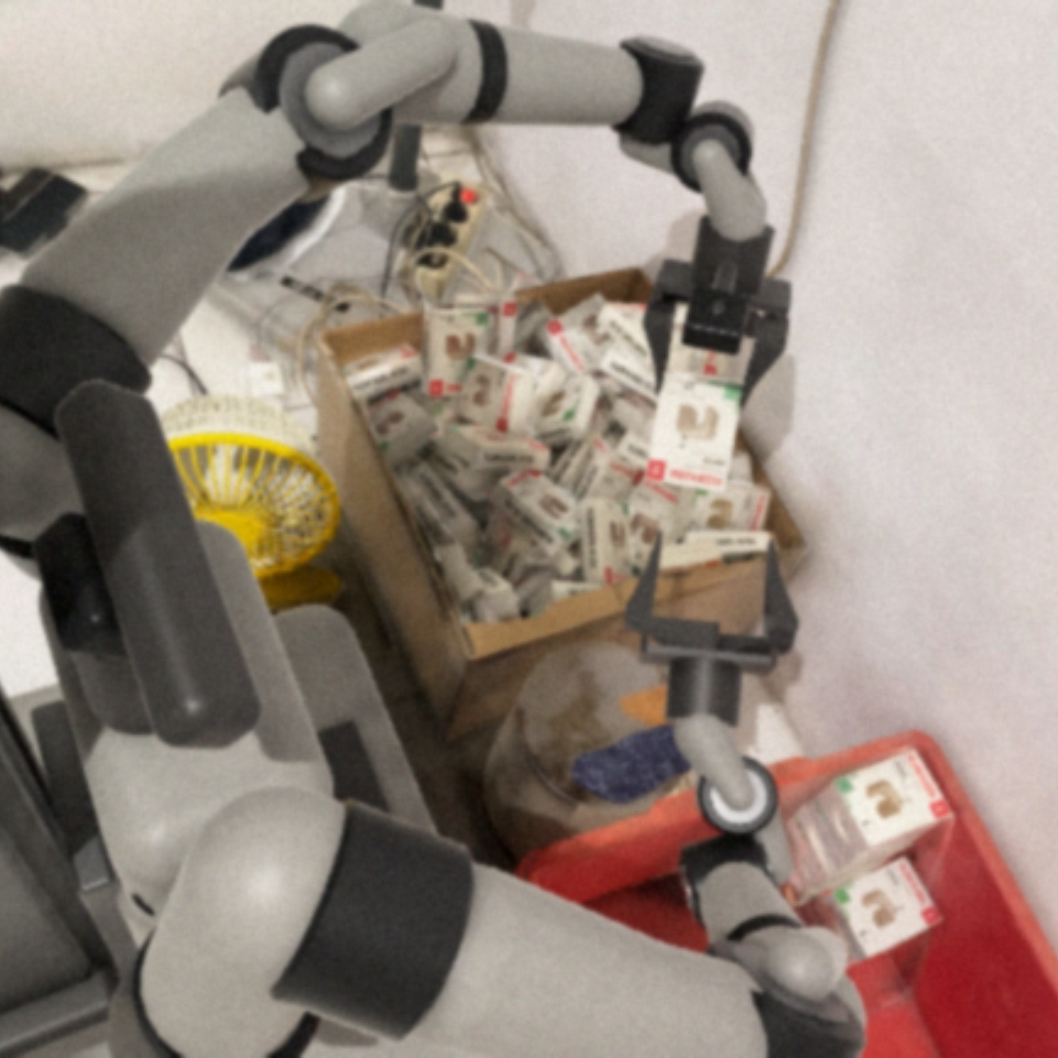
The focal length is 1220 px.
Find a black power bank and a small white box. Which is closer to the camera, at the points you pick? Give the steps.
Black power bank: pixel (33, 219), depth ~ 155.0 cm
Small white box: pixel (679, 459), depth ~ 98.6 cm
Comparison: 98.6 < 155.0
Closer: small white box
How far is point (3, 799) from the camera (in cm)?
57.2
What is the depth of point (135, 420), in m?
0.549
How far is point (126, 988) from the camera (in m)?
0.595
